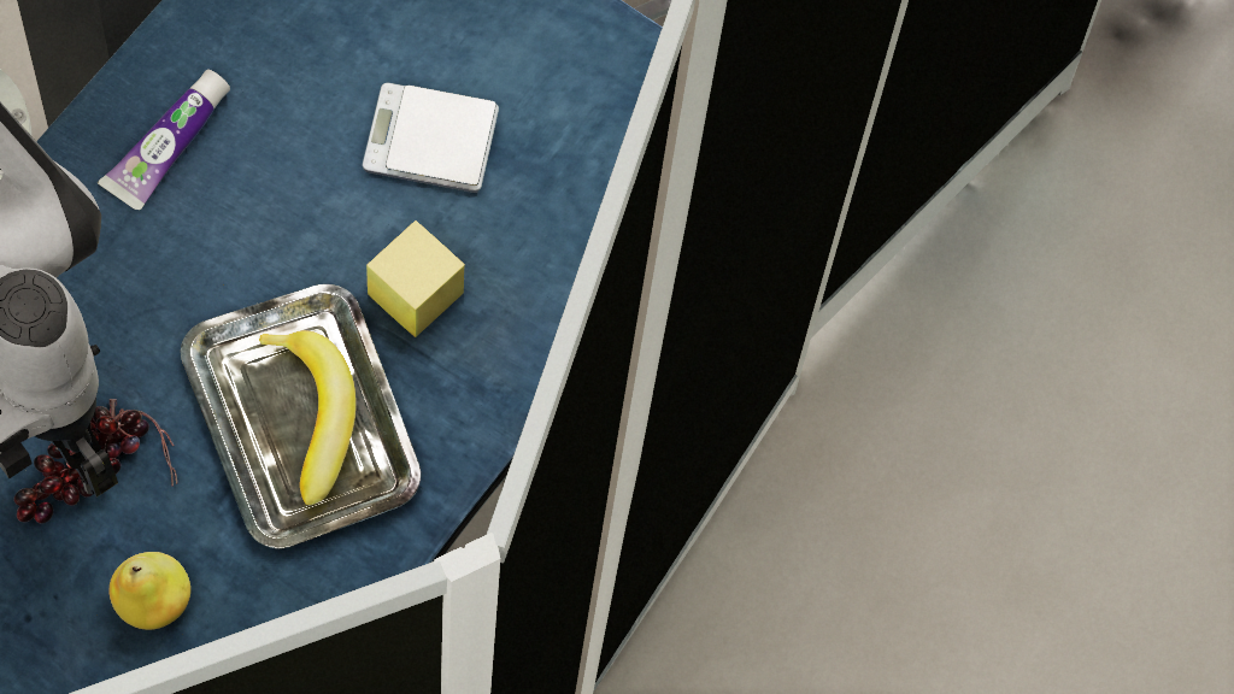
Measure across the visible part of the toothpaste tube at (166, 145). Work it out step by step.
Real size ≈ 13.7 cm
Opposite edges: (116, 197), (210, 102)
Size in pixels = √((210 − 116)² + (197 − 102)²) = 134 px
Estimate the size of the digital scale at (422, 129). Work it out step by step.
Real size ≈ 12.6 cm
Opposite edges: (371, 125), (490, 148)
Size in pixels = √((490 − 371)² + (148 − 125)²) = 121 px
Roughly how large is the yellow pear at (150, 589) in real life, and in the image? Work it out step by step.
Real size ≈ 7.6 cm
Opposite edges: (114, 608), (186, 572)
Size in pixels = √((186 − 114)² + (608 − 572)²) = 80 px
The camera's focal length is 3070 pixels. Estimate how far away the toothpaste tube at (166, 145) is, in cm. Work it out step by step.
Depth = focal length × real size ÷ size in pixels = 3070 × 13.7 ÷ 134 = 313.9 cm
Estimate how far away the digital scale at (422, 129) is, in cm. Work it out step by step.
Depth = focal length × real size ÷ size in pixels = 3070 × 12.6 ÷ 121 = 319.7 cm
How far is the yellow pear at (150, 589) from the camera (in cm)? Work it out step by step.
Depth = focal length × real size ÷ size in pixels = 3070 × 7.6 ÷ 80 = 291.6 cm
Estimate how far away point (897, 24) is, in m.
3.017
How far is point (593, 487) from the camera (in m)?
2.724
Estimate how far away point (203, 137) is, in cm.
316.5
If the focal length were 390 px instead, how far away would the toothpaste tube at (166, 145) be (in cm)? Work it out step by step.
Depth = focal length × real size ÷ size in pixels = 390 × 13.7 ÷ 134 = 39.9 cm
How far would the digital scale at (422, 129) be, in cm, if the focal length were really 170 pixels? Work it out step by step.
Depth = focal length × real size ÷ size in pixels = 170 × 12.6 ÷ 121 = 17.7 cm
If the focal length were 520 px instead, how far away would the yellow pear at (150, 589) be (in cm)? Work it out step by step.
Depth = focal length × real size ÷ size in pixels = 520 × 7.6 ÷ 80 = 49.4 cm
